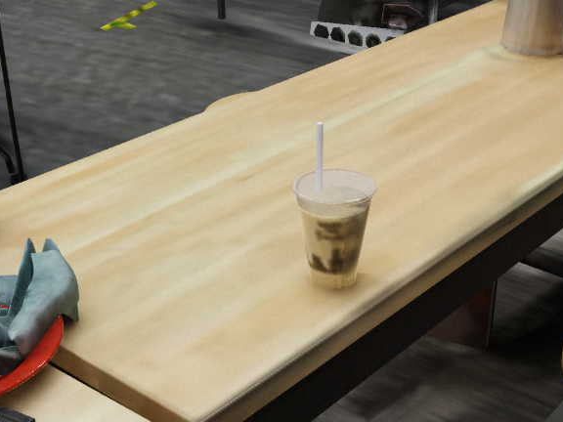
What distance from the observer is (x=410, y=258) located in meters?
1.294

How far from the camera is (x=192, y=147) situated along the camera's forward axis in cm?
161.5

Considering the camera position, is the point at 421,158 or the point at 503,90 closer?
the point at 421,158

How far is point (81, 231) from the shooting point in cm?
135.9

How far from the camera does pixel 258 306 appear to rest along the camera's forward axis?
1190mm

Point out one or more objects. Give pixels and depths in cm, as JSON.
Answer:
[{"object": "red plate", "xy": [40, 358], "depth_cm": 104.6}, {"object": "iced drink", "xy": [347, 195], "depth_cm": 116.8}]

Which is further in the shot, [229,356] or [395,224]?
[395,224]

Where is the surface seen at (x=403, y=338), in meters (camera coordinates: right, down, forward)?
(0.158, 0.166, 1.304)

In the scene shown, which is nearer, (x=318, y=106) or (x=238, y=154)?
(x=238, y=154)

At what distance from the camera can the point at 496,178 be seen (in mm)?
1515

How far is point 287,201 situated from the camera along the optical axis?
1.441m

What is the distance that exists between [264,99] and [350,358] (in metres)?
0.724

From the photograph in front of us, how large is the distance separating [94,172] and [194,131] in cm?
21.7

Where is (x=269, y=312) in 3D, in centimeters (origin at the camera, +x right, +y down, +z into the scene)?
(-1.4, 11.9, 117.9)

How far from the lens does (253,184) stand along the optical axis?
58.82 inches

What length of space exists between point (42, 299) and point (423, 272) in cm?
47.2

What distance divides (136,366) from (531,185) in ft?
2.305

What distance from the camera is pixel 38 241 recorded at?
4.370ft
